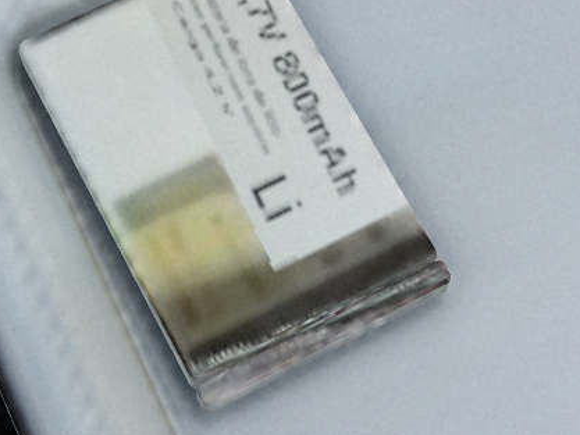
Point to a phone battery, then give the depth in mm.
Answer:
(214, 49), 202 mm

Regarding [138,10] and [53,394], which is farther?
[138,10]

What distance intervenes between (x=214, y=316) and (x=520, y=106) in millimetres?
49

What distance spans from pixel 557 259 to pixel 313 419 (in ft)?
0.120

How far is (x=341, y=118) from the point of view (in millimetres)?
200

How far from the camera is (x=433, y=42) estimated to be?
0.210 m

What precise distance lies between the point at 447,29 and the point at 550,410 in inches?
2.03

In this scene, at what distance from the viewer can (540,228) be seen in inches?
7.96

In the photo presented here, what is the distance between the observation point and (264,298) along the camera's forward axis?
0.631 ft

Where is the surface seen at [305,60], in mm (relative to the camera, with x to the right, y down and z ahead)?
(2, -20, 202)

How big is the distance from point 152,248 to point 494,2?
57 millimetres

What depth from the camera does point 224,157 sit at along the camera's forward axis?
7.79 inches

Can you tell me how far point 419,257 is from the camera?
7.65 inches

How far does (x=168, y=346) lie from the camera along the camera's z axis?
0.196m

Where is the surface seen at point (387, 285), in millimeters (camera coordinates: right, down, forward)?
(12, 8, 194)

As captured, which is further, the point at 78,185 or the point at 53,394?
the point at 78,185

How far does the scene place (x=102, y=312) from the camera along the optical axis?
19.2 cm
